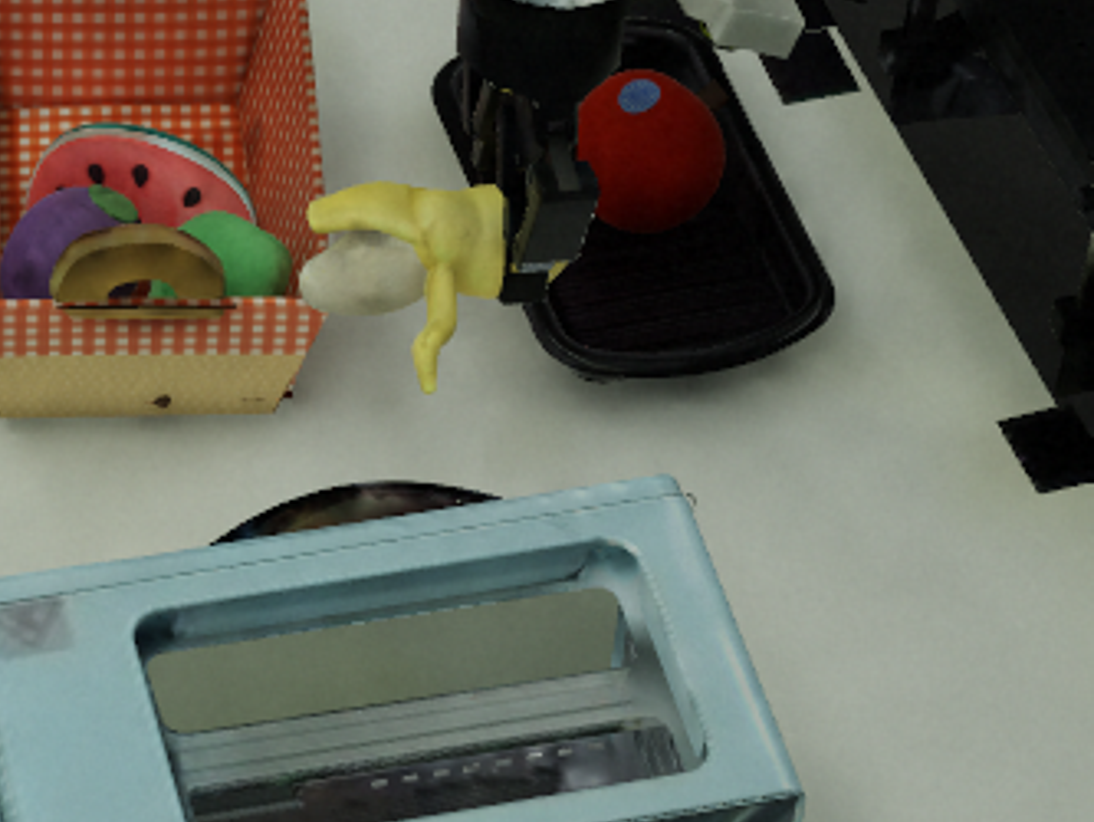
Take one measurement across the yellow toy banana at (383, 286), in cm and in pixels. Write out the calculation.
Physical span ≈ 9.2 cm
Edges: (299, 284), (498, 290)
Apparent span = √((498 − 299)² + (290 − 284)²) = 199 px
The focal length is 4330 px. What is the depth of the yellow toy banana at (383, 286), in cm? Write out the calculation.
Distance from the camera = focal length × physical span / apparent span = 4330 × 9.2 / 199 = 200.2 cm
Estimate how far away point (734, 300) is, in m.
2.180
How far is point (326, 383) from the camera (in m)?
2.140
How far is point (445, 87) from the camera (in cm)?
224.0
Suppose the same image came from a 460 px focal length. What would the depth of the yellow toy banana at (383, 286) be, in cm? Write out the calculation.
Distance from the camera = focal length × physical span / apparent span = 460 × 9.2 / 199 = 21.3 cm
